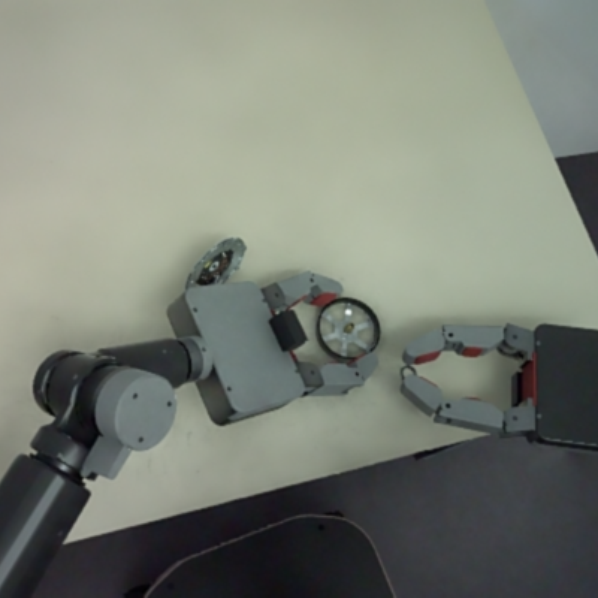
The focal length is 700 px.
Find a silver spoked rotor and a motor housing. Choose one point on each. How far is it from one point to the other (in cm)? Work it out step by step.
Silver spoked rotor: pixel (350, 334), depth ≈ 92.4 cm
Motor housing: pixel (217, 259), depth ≈ 85.5 cm
Gap in the image plane ≈ 19.5 cm
Depth gap = 92.4 - 85.5 = 6.9 cm
Straight-line distance = √(gap in the image plane² + depth gap²) = √(19.5² + 6.9²) = 20.7 cm
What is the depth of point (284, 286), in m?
0.842
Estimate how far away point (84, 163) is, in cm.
96.5
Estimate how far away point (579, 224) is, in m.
1.067
